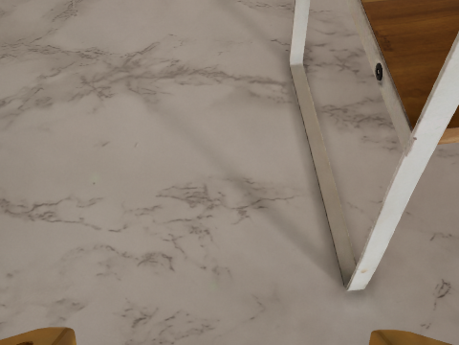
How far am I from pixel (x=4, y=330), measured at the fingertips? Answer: Approx. 286 mm.
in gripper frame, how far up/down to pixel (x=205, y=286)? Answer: Down by 152 mm.
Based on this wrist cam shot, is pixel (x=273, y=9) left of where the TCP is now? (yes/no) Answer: No.
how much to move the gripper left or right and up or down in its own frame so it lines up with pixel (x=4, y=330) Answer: Left by 139 mm, then down by 172 mm.
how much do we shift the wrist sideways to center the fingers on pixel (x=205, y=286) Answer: Left by 8 mm.
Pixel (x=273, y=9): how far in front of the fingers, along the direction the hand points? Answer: Approx. 437 mm.
